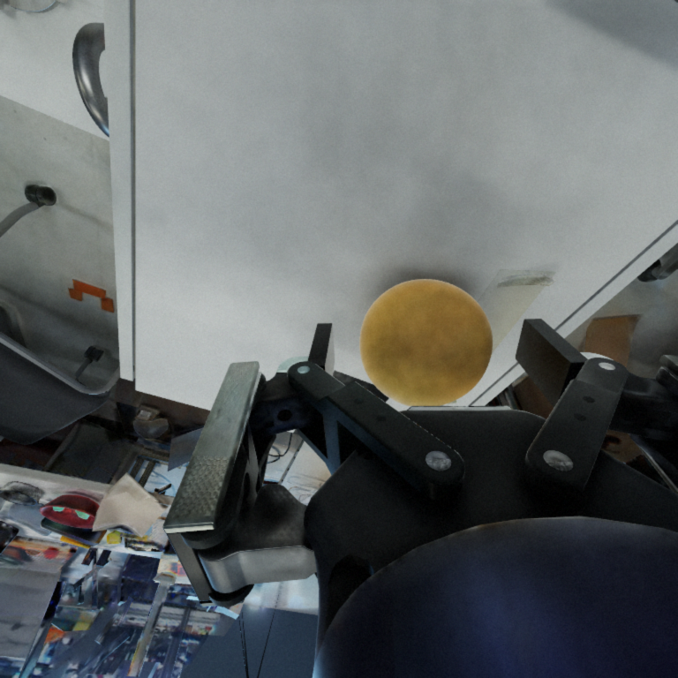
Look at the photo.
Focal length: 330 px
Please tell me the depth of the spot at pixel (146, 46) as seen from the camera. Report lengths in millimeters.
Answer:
It's roughly 123 mm from the lens.
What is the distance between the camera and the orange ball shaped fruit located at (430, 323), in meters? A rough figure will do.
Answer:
Somewhere near 0.14 m.
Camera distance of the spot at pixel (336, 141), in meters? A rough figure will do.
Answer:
Roughly 0.14 m from the viewpoint.
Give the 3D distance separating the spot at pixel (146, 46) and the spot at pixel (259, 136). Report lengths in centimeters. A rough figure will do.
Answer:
5 cm
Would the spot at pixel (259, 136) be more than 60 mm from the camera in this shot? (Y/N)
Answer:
Y.
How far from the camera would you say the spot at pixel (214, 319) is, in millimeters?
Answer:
Close to 207 mm.
